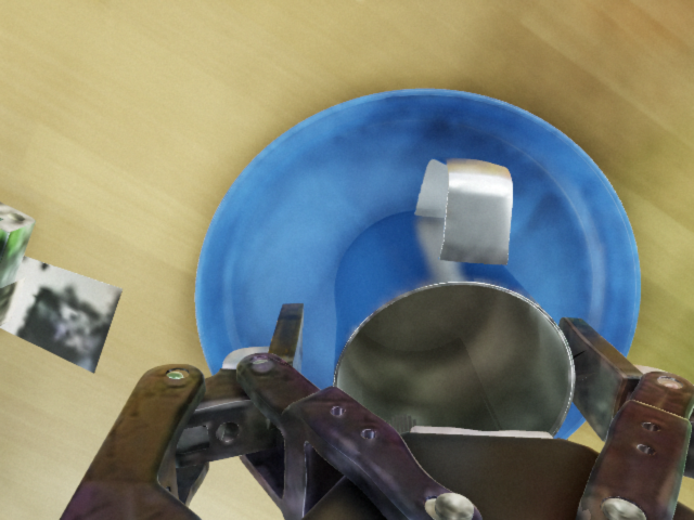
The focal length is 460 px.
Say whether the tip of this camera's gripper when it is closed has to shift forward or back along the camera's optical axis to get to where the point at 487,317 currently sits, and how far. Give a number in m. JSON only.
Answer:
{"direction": "forward", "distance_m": 0.034}

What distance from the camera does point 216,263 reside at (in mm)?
195

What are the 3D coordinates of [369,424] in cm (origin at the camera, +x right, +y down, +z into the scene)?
(0.4, 3.1, 8.7)

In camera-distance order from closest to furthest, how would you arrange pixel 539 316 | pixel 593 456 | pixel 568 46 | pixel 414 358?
pixel 593 456, pixel 539 316, pixel 568 46, pixel 414 358

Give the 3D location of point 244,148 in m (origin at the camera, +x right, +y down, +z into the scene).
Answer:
(-0.043, -0.046, 0.193)

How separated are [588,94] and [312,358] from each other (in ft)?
0.537

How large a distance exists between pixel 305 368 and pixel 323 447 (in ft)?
0.464

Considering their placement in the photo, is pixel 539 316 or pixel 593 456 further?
pixel 539 316

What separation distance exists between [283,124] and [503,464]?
14.9 centimetres

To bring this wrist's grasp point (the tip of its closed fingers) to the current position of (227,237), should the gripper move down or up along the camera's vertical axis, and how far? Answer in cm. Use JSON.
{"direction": "up", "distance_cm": 3.1}

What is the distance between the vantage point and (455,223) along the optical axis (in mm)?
118

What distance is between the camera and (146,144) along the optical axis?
193 mm

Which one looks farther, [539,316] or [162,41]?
[162,41]

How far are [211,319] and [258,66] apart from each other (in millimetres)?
106

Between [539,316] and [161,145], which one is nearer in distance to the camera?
[539,316]

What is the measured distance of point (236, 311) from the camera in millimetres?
214

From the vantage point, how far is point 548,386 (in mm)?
143

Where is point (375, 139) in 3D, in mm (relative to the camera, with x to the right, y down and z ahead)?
(12, -49, 189)

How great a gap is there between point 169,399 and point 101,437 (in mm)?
181

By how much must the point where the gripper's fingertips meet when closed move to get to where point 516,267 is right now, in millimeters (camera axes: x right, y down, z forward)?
(47, -19, 35)

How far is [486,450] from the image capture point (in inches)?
3.60

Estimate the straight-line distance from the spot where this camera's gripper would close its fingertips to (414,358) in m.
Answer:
0.048

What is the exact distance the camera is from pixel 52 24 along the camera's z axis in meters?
0.178

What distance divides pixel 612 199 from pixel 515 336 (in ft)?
0.211

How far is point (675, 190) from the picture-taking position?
19.7cm

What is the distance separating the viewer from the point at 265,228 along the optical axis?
0.201 metres

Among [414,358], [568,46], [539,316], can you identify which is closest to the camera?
[539,316]
